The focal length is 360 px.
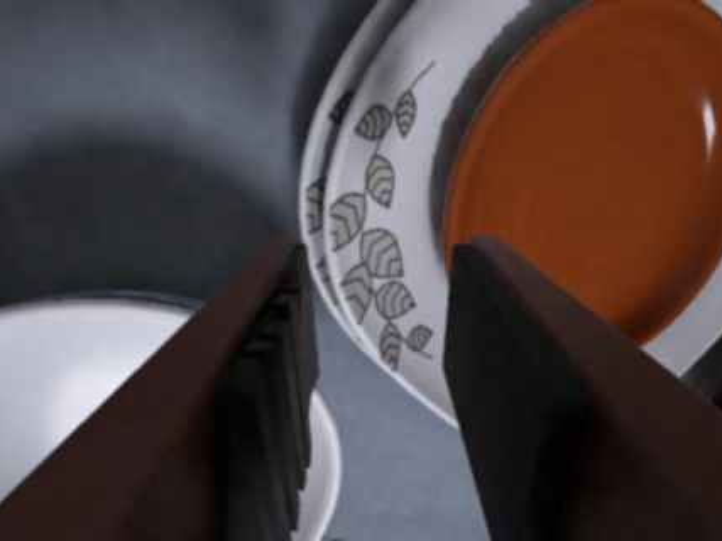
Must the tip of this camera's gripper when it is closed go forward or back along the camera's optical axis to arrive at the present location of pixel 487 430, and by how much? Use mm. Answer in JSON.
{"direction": "back", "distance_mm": 23}

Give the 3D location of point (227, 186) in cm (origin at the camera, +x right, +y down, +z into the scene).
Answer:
(-4.7, -2.9, 12.5)

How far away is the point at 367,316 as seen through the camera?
0.395ft

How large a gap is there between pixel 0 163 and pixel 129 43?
5.2 centimetres

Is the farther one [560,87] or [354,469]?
[354,469]

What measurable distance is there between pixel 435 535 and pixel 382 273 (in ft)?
0.636

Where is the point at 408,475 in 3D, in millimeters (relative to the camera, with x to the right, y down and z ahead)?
(26, 115, 203)

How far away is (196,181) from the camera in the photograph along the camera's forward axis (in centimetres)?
12.2

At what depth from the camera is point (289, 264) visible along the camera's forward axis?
0.051 m

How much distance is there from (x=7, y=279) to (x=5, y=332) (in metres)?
0.038

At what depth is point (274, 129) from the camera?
12.5 centimetres

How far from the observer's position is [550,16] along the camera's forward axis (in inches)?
4.95

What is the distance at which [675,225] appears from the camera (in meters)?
0.167

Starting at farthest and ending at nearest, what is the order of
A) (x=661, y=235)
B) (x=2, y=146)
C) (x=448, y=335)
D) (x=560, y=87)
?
(x=661, y=235), (x=560, y=87), (x=2, y=146), (x=448, y=335)

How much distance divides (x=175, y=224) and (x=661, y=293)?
8.25 inches

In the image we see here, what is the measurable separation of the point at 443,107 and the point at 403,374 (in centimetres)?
9.2

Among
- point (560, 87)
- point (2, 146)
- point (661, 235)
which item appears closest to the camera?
point (2, 146)

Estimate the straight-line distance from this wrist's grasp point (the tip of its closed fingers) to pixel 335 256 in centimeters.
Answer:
4.5

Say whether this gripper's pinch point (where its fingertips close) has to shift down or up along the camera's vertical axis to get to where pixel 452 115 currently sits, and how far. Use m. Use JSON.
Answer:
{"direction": "up", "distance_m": 0.060}

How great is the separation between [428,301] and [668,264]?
0.391 feet

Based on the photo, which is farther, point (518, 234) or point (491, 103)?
point (518, 234)

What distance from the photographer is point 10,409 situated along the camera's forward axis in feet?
0.355

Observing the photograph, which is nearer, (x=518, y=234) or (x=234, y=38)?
(x=234, y=38)

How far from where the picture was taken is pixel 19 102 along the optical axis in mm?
100

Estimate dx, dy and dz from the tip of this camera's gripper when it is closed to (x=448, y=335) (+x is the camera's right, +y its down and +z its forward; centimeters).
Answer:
(1.1, 0.4, -0.2)

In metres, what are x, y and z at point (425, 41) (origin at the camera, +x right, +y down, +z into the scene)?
(0.018, -0.065, 0.103)

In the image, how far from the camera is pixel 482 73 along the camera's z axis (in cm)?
12.4
